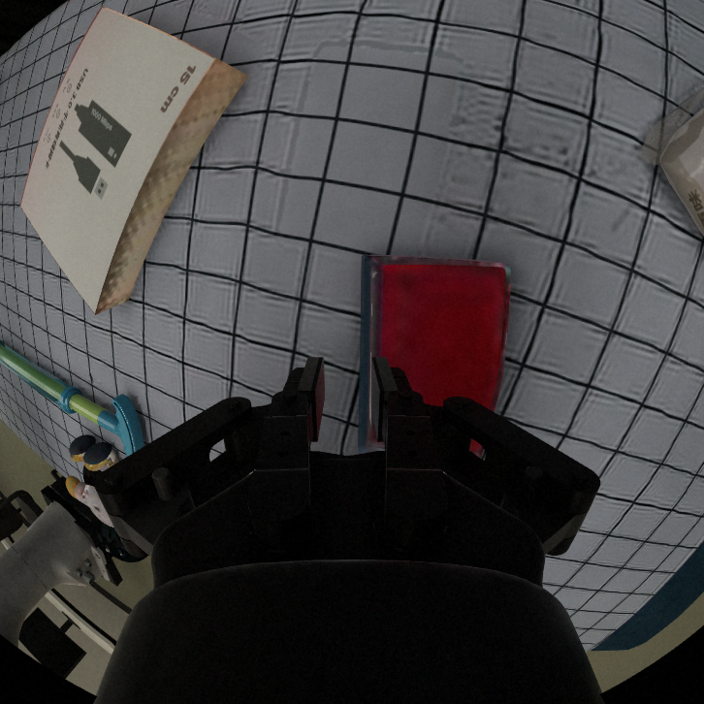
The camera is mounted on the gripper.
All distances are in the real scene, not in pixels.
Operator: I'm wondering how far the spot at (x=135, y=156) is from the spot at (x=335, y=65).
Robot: About 13.7 centimetres.
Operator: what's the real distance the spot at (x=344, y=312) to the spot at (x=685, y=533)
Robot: About 36.5 centimetres.
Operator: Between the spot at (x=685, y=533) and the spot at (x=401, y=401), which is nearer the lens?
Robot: The spot at (x=401, y=401).
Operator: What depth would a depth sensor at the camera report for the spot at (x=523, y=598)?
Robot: About 2.9 centimetres.
